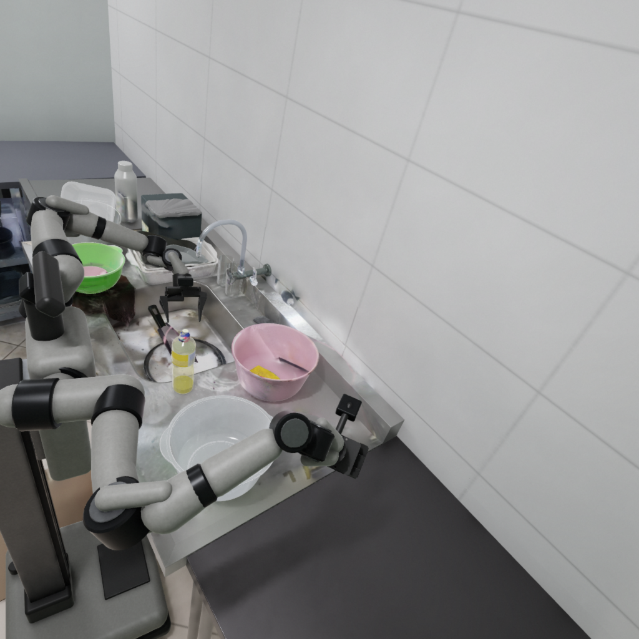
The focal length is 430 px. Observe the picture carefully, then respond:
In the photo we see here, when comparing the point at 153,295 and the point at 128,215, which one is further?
the point at 128,215

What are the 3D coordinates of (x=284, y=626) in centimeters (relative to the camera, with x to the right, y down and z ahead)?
(-7.2, 64.1, 89.3)

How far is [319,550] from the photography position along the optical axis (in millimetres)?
1035

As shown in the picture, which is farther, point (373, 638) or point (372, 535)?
point (372, 535)

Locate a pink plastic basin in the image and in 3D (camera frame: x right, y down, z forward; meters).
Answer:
(287,344), at (-0.113, 0.089, 1.509)

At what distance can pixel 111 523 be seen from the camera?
610 mm

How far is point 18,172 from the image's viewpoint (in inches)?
88.80

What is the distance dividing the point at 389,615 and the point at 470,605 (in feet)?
0.68

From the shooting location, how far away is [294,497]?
1129 millimetres

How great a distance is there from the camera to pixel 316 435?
731mm

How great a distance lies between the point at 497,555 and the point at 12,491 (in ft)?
4.04

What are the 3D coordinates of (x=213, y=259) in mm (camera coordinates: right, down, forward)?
(-460, -260, 1852)

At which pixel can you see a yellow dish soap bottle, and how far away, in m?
[185, 342], 1.224 m

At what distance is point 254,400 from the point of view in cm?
137.5

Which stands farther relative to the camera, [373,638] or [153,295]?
[153,295]

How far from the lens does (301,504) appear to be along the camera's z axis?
1.12 metres

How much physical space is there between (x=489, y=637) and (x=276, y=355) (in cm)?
97.7

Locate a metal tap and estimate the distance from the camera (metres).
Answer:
[242,273], 1.664 metres

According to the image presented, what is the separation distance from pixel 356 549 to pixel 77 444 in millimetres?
714

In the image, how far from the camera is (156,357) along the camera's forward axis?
62.40 inches
